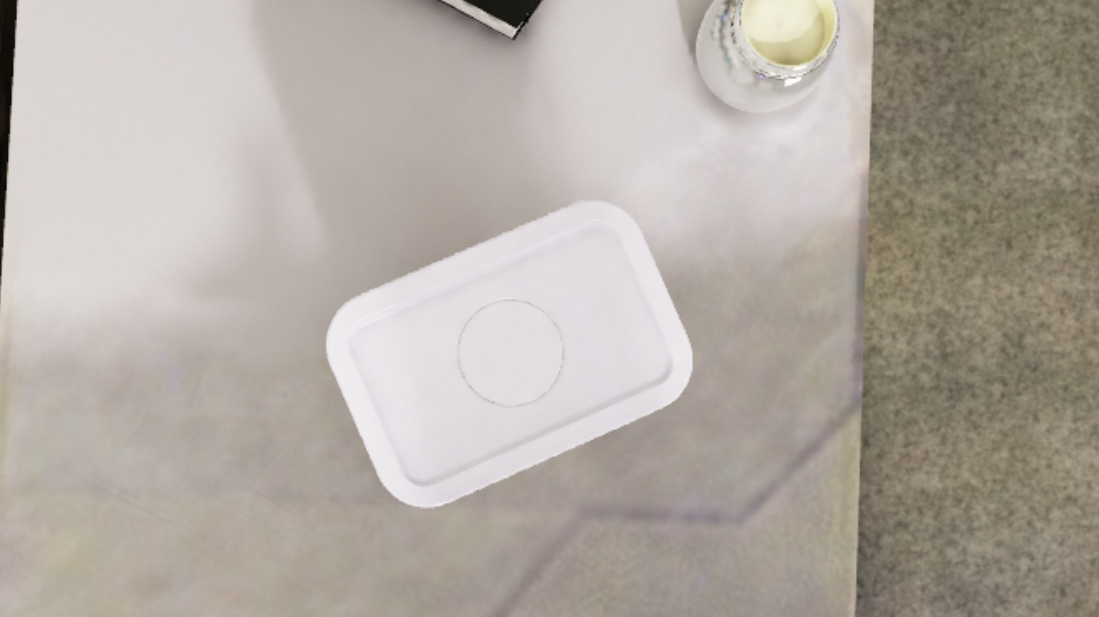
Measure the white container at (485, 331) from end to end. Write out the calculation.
True size ≈ 15.8 cm
Endpoints: (354, 420), (663, 285)
Size in the image = √((663 − 354)² + (420 − 285)²) = 337 px
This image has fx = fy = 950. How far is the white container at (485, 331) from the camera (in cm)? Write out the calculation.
Distance = focal length × true size / size in the image = 950 × 15.8 / 337 = 44.5 cm
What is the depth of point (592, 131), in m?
0.61
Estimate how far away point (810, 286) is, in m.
0.62
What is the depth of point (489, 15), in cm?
59.1
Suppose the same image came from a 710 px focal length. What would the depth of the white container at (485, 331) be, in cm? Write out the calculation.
Distance = focal length × true size / size in the image = 710 × 15.8 / 337 = 33.3 cm
